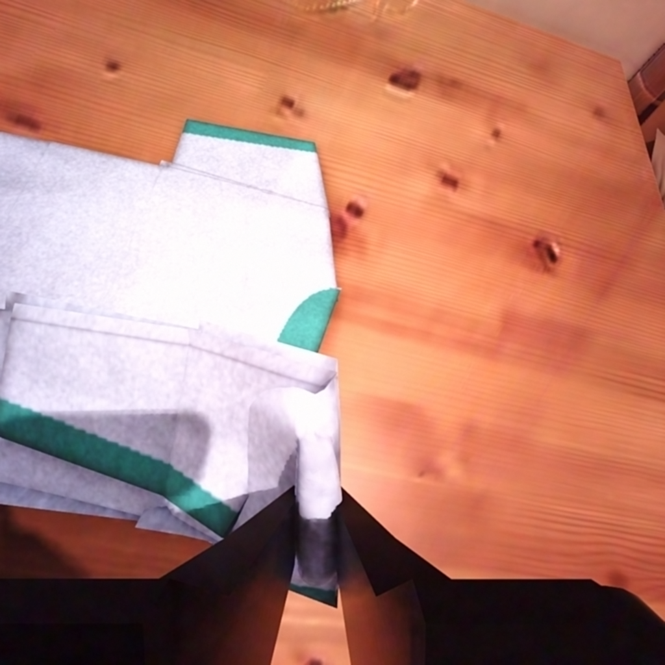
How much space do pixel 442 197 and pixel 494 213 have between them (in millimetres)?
53

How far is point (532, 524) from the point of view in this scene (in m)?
0.234

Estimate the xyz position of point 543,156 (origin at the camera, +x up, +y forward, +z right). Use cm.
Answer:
(19.0, 39.0, 22.8)

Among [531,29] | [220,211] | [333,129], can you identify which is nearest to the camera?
[220,211]

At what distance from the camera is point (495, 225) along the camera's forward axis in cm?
33.3

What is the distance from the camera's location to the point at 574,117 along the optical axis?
433 mm

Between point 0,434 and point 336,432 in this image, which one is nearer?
point 336,432

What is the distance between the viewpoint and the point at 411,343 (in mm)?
266

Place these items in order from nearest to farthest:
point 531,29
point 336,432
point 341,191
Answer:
point 336,432 → point 341,191 → point 531,29

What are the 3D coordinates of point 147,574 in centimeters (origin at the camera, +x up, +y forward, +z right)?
(-12.2, 18.3, -9.4)

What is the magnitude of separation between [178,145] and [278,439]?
268mm

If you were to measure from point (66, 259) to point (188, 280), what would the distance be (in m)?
0.076

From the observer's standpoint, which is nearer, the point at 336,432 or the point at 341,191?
the point at 336,432

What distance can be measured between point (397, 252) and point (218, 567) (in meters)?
0.265

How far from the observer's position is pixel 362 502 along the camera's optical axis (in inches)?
8.55

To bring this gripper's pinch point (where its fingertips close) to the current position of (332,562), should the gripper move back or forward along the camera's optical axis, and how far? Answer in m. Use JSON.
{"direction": "back", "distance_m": 0.017}

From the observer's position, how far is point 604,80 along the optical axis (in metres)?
0.485

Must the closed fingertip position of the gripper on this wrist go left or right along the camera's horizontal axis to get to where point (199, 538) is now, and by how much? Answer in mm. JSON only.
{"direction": "left", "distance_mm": 49}

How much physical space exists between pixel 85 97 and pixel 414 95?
1.006 ft

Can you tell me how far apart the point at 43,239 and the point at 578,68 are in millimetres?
644

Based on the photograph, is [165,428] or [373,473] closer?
[165,428]

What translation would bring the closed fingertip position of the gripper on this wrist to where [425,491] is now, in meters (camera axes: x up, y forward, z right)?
(-0.045, 0.113, 0.063)

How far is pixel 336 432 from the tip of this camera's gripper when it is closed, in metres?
0.025

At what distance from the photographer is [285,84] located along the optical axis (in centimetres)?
34.7

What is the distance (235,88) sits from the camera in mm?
331

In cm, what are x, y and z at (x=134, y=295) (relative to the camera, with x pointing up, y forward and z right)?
(2.4, 23.0, -12.7)

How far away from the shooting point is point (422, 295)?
0.935 feet
